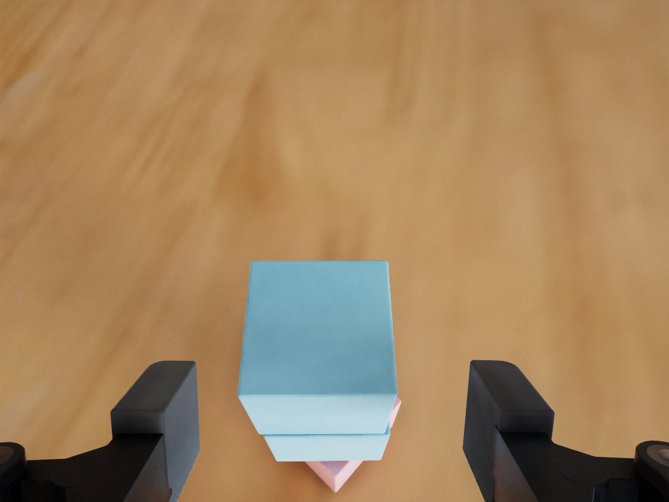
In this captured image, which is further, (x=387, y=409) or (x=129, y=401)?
(x=387, y=409)

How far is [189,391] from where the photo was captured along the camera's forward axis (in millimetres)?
86

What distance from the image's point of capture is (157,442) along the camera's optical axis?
71 mm

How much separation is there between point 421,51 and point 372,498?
9.41 inches

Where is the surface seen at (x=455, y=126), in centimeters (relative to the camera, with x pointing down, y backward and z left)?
(-6.4, -26.0, -6.3)

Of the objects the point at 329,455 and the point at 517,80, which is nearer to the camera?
the point at 329,455

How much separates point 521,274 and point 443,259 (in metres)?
0.033

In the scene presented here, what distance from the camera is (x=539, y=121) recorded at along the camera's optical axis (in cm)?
26.2

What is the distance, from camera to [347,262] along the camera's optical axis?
0.109m

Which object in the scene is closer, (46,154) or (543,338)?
(543,338)

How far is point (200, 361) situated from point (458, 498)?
0.337 ft

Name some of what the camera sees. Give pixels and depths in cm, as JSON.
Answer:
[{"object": "pink building block", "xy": [334, 479], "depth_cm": 14.4}]

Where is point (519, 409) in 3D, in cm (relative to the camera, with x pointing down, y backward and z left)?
(2.3, -7.3, -2.7)

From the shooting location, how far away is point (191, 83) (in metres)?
0.279

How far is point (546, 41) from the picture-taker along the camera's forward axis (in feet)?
0.981

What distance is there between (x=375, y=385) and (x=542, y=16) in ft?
0.997

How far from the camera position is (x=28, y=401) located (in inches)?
7.19

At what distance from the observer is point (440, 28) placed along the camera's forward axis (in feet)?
1.005
